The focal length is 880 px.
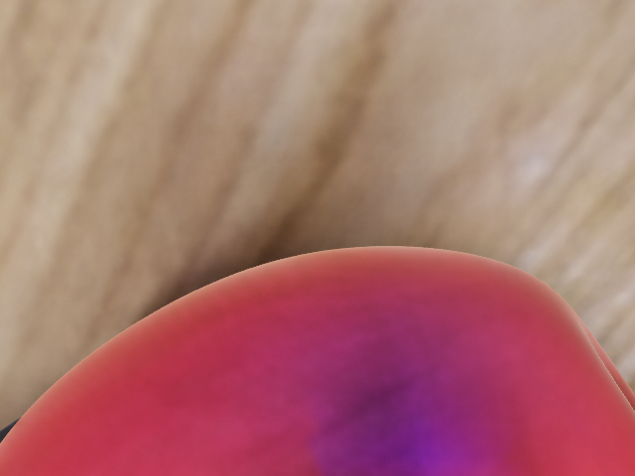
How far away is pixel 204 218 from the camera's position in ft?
0.401

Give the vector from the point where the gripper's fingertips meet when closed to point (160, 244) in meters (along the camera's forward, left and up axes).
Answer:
(0.009, 0.025, 0.026)

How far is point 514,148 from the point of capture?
0.115 meters

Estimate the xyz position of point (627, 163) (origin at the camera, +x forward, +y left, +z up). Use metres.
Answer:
(0.115, -0.041, 0.010)

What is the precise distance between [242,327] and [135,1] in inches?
1.97

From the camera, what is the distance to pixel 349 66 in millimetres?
111

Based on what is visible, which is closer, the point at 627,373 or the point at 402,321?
the point at 402,321

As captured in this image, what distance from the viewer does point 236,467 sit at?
6.7 centimetres

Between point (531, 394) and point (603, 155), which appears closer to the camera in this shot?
point (531, 394)

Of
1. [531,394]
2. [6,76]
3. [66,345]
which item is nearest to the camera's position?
[531,394]

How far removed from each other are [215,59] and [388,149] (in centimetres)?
2.5

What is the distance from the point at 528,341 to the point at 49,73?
71mm

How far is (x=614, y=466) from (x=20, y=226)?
3.46 inches

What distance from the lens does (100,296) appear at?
5.10 inches

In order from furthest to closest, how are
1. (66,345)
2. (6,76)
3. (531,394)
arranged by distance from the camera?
(66,345), (6,76), (531,394)

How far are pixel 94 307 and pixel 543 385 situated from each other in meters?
0.079

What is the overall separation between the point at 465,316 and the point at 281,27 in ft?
0.162

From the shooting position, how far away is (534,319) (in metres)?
0.077

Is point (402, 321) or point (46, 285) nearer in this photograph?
point (402, 321)

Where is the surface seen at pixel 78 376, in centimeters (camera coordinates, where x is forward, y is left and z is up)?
(8.6, 2.3, -1.4)

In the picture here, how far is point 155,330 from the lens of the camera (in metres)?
0.085

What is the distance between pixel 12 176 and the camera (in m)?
0.120

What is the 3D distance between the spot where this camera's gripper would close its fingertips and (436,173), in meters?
0.038

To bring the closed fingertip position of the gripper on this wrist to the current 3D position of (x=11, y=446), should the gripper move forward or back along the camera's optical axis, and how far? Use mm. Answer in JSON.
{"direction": "back", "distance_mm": 31}

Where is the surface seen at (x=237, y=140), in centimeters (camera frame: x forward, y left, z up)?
(11.6, 1.1, 1.3)

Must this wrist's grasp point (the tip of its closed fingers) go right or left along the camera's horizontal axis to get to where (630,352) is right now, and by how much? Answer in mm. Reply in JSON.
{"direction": "right", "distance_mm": 43}

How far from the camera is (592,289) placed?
0.411 feet
